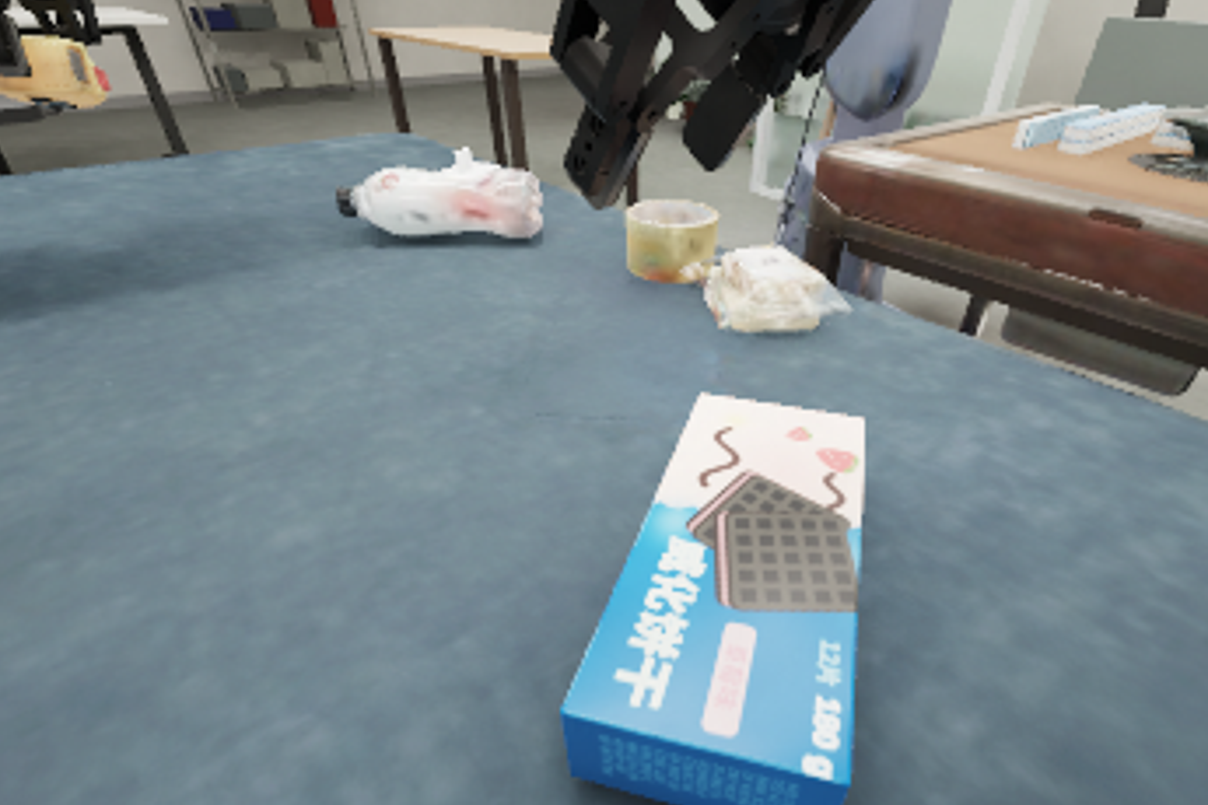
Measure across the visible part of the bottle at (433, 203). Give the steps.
Physical size ≈ 18.8 cm
Edge pixels: (358, 203), (541, 203)
Size in the image = 541 − 358 = 183 px
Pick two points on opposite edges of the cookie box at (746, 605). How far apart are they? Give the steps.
Physical size ≈ 9.4 cm
Edge pixels: (623, 572), (857, 636)
Size in the image = √((857 − 623)² + (636 − 572)²) = 243 px
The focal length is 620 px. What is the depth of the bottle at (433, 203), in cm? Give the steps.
Depth = focal length × physical size / size in the image = 620 × 18.8 / 183 = 63.7 cm
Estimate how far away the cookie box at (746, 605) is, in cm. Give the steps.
Depth = focal length × physical size / size in the image = 620 × 9.4 / 243 = 24.0 cm
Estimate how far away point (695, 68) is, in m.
0.180
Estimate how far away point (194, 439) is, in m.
0.387
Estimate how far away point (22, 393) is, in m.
0.419
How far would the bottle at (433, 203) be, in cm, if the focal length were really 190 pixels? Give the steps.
Depth = focal length × physical size / size in the image = 190 × 18.8 / 183 = 19.5 cm
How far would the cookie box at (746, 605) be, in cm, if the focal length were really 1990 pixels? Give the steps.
Depth = focal length × physical size / size in the image = 1990 × 9.4 / 243 = 77.0 cm
